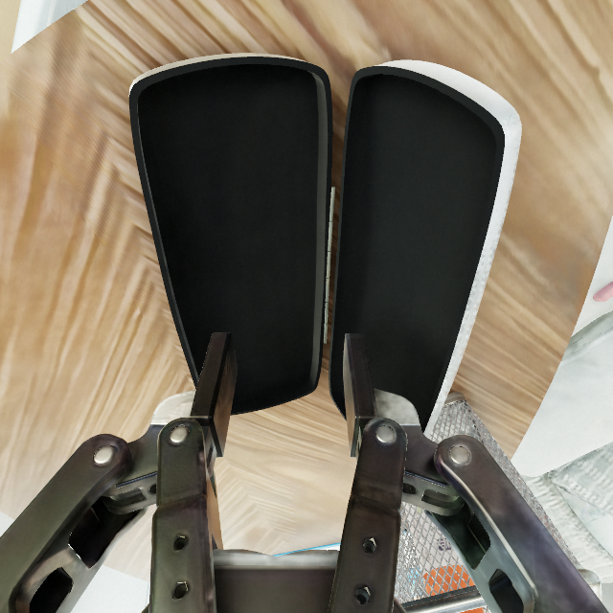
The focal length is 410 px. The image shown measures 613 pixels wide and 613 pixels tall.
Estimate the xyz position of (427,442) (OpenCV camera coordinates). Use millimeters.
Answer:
(34, 38, 114)

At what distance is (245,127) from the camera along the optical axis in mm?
136

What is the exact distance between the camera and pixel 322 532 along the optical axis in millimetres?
383

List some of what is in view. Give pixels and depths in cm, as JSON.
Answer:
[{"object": "mesh pen holder", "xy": [442, 601], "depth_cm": 17.2}, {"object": "glasses case", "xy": [215, 212], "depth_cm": 15.4}]

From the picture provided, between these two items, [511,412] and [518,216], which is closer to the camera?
[518,216]

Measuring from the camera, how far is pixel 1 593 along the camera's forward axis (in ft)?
0.27

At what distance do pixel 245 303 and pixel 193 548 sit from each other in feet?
0.38

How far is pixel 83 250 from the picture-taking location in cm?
16.7

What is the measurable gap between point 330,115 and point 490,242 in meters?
0.06

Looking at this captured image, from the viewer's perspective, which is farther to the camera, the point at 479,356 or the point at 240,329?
the point at 479,356

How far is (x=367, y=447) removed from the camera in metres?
0.11

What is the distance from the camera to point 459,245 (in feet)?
0.40

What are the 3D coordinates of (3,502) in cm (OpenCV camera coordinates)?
(-21.7, 14.0, 29.4)

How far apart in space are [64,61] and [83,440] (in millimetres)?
213

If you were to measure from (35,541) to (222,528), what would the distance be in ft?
1.00

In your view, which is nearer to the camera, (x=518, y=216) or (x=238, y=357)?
(x=518, y=216)

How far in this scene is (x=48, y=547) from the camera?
0.09m

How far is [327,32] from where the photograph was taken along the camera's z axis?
126mm
